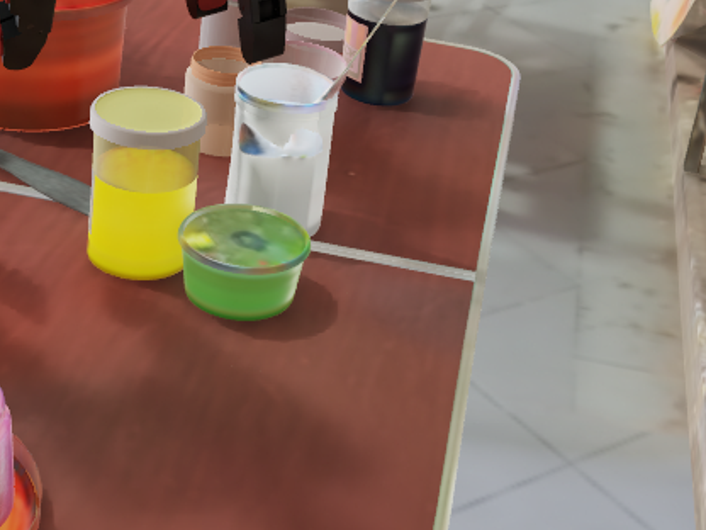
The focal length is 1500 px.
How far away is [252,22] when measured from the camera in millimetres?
1516

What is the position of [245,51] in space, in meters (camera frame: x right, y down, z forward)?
(-0.111, -0.220, 1.557)

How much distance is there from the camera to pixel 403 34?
1.755 meters

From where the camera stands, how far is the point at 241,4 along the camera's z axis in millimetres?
1521

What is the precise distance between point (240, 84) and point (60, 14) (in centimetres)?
23.1

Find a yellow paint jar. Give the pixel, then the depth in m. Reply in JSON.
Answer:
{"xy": [123, 226], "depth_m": 1.369}

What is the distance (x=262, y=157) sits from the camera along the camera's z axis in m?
1.441

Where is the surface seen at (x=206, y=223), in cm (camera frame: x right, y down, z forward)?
(-13.5, -3.8, 139.1)

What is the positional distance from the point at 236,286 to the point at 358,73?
20.70 inches

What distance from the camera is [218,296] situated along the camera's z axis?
4.417 feet

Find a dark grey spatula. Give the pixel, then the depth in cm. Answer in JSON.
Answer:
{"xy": [55, 182], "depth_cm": 153.4}

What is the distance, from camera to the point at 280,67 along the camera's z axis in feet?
4.899

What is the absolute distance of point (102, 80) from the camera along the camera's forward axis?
1.654 m

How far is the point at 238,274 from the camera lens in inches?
52.21
